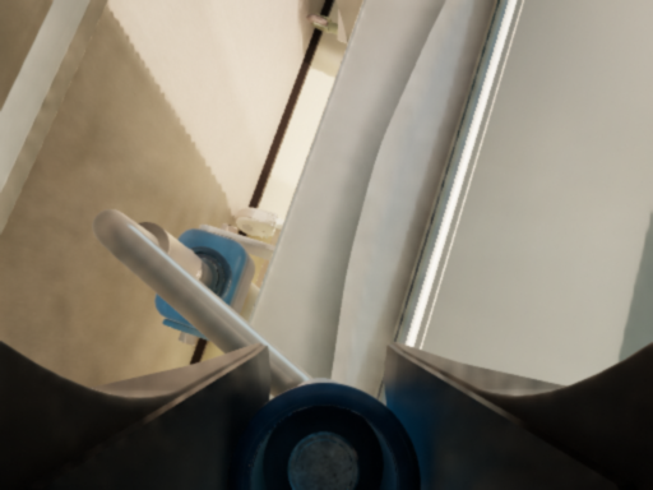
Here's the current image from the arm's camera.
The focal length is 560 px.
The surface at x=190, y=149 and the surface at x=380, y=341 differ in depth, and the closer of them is the surface at x=380, y=341.
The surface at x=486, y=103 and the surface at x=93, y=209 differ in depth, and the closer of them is the surface at x=486, y=103.
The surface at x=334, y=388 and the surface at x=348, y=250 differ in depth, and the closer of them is the surface at x=334, y=388.
